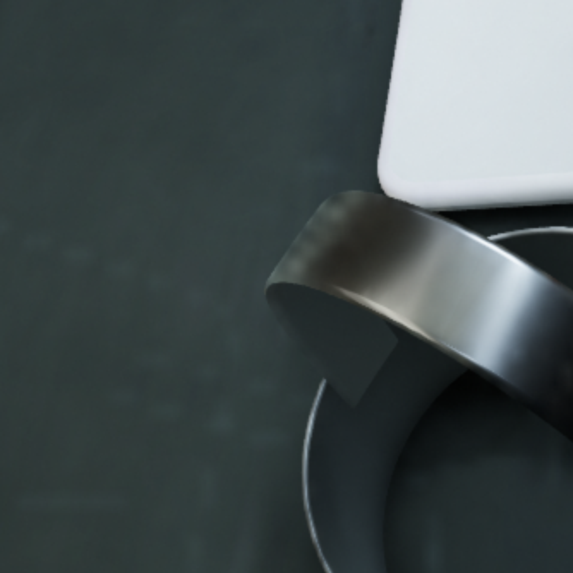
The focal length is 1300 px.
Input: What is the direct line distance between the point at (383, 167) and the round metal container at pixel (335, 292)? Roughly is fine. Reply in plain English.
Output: The point at (383, 167) and the round metal container at pixel (335, 292) are 10 centimeters apart.
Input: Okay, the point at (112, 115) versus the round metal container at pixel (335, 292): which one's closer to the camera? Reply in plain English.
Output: Between the point at (112, 115) and the round metal container at pixel (335, 292), the one that comes first in depth is the round metal container at pixel (335, 292).
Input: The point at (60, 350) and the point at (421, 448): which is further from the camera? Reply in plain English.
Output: In terms of distance to the camera, between the point at (60, 350) and the point at (421, 448) the larger belongs to the point at (60, 350).
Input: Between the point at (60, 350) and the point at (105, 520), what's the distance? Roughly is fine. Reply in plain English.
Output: Measured in 3D, the distance from the point at (60, 350) to the point at (105, 520) is 4 centimeters.
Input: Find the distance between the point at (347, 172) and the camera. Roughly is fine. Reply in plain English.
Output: The camera is separated from the point at (347, 172) by 25 centimeters.
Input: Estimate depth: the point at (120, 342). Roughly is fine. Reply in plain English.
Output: The distance from the camera to the point at (120, 342) is 25 centimeters.
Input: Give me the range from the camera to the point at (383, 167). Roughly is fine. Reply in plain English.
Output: The depth of the point at (383, 167) is 23 centimeters.
